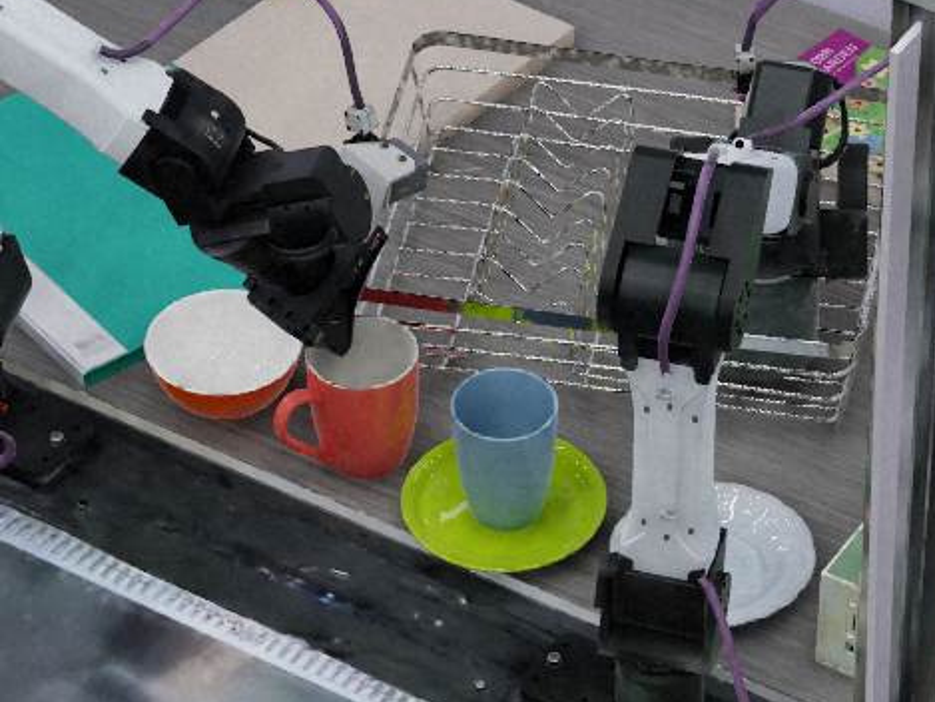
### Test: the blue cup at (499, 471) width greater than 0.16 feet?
Yes

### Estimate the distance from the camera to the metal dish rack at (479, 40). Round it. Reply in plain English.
Estimated at 13 feet.

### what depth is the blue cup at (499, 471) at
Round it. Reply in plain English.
Roughly 12 feet.

